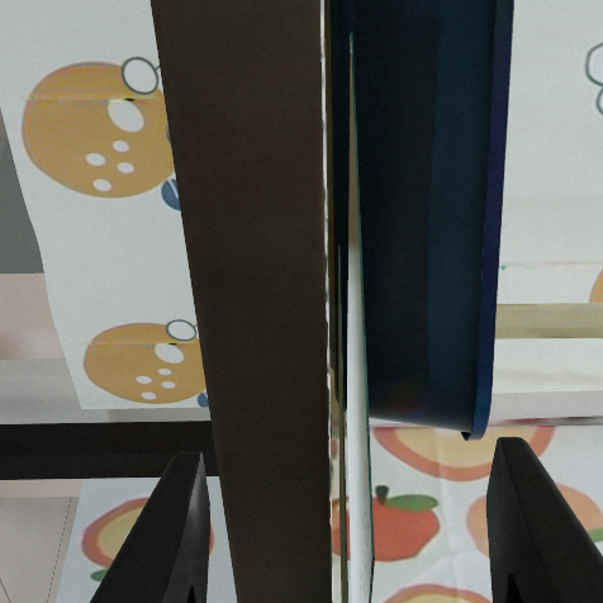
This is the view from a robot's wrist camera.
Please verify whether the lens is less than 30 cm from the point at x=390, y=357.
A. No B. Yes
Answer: A
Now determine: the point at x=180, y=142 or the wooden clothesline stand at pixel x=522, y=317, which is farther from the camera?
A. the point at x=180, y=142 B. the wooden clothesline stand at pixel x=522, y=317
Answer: B
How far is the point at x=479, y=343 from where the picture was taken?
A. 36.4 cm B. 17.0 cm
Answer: A
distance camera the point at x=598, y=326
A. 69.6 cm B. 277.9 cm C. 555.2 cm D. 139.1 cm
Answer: A
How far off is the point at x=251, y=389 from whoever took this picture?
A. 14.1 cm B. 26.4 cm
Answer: A
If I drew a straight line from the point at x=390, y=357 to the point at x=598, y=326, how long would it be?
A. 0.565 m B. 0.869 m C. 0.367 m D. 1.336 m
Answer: C
